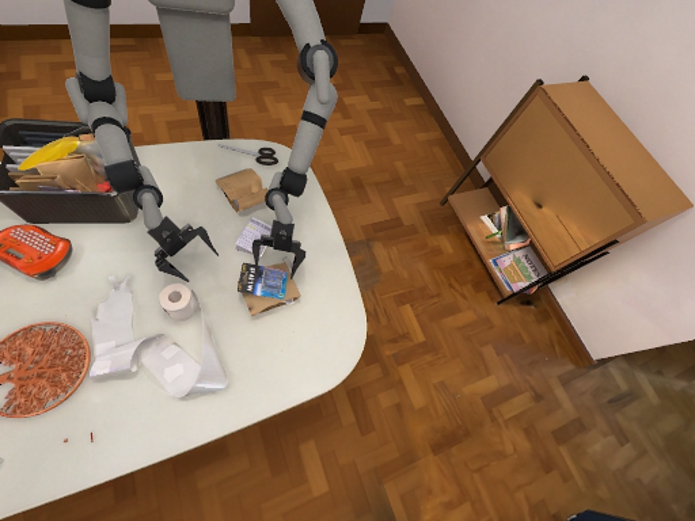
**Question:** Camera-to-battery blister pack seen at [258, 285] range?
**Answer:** 0.925 m

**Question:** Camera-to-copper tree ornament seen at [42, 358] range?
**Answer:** 0.798 m

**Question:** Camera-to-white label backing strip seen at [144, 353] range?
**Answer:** 0.851 m

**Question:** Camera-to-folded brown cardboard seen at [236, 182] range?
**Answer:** 1.072 m

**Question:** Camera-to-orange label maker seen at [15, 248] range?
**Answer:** 0.839 m

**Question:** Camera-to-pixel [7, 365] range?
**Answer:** 0.778 m

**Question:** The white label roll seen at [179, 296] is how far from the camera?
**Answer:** 0.881 m

